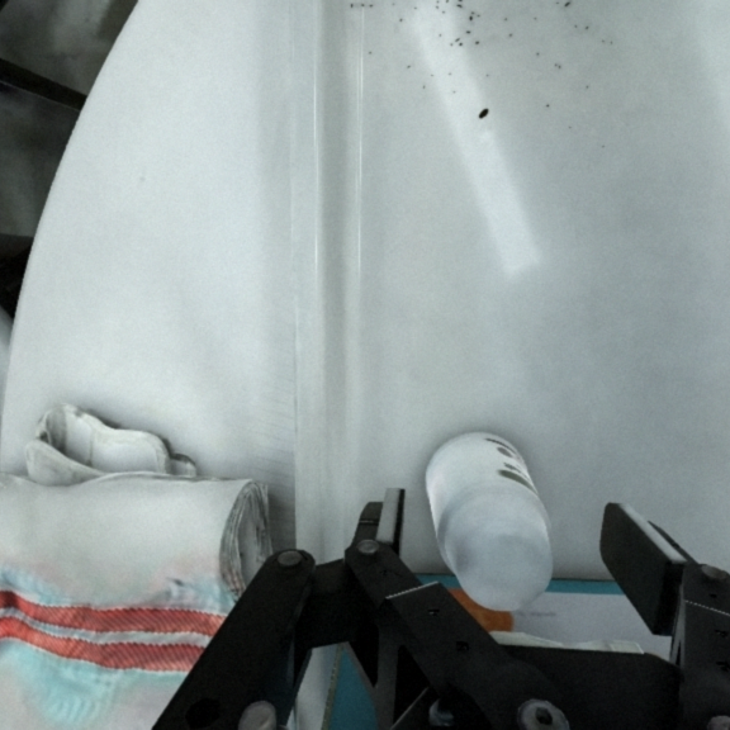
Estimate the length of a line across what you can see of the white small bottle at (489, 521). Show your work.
Actual size ≈ 3.8 cm
Endpoints: (437, 539), (542, 504)
Size in pixels = √((542 - 437)² + (539 - 504)²) = 111 px
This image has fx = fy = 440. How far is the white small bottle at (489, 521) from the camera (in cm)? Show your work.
Depth = focal length × actual size / size in pixels = 440 × 3.8 / 111 = 15.1 cm
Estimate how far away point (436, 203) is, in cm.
18.8
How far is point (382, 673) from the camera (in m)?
0.090
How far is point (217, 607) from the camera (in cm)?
17.6
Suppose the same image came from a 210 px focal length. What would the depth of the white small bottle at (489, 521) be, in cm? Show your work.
Depth = focal length × actual size / size in pixels = 210 × 3.8 / 111 = 7.2 cm
